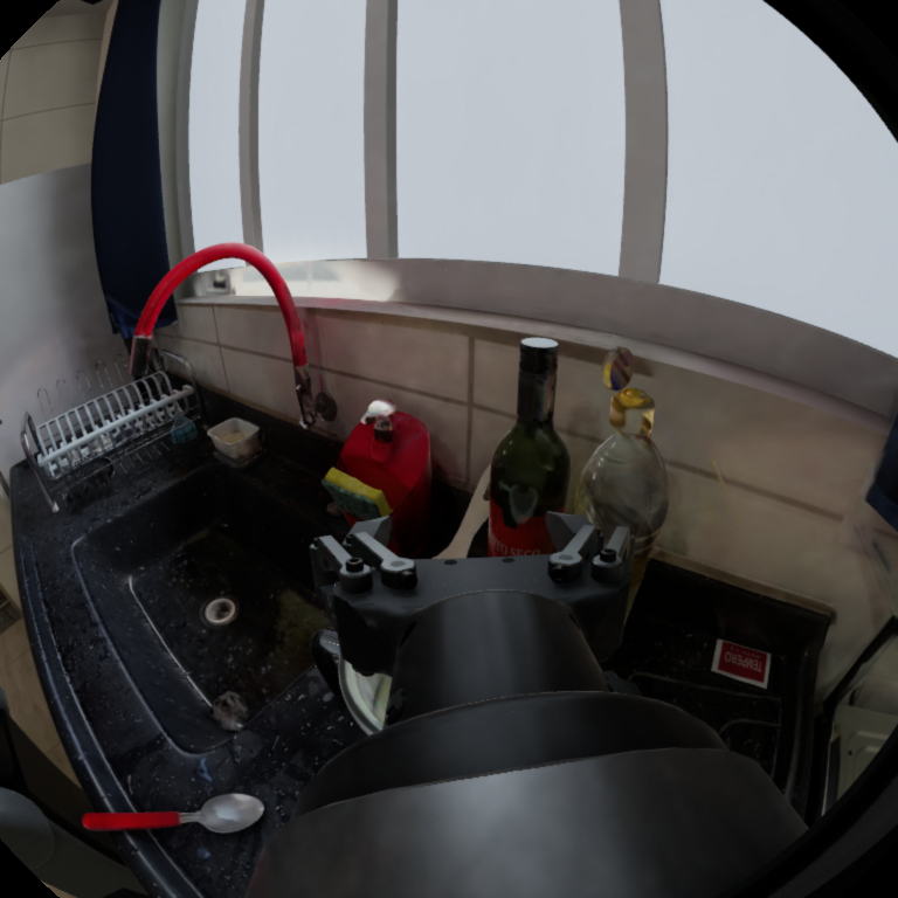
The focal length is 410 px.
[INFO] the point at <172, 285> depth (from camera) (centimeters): 37.1
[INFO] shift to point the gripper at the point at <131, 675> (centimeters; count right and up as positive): (-37.8, -23.2)
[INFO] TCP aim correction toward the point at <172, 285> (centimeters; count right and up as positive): (-32.9, 20.8)
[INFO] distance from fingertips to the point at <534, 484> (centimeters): 10.8
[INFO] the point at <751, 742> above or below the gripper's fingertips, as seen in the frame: below
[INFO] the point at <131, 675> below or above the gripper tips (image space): below
